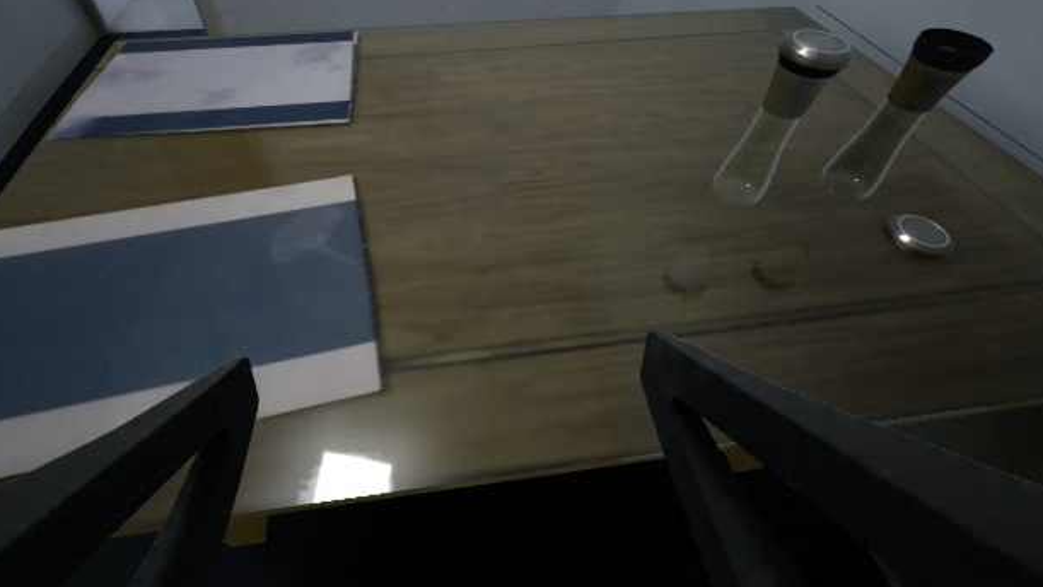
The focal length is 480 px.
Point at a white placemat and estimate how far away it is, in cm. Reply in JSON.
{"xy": [233, 96], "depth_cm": 76.6}
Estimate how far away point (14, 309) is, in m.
0.494
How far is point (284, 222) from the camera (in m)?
0.577
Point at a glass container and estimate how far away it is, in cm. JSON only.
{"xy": [765, 137], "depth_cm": 53.2}
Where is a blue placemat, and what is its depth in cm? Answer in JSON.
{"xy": [156, 299], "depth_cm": 50.2}
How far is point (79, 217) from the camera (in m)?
0.584
